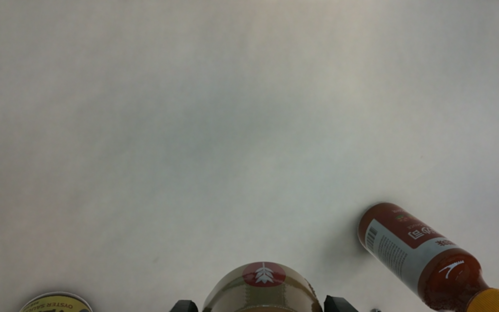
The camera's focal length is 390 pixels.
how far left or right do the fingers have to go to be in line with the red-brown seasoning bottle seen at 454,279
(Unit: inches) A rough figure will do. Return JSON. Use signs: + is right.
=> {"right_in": 5}
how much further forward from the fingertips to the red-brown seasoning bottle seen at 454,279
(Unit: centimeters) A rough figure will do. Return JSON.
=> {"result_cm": 14}
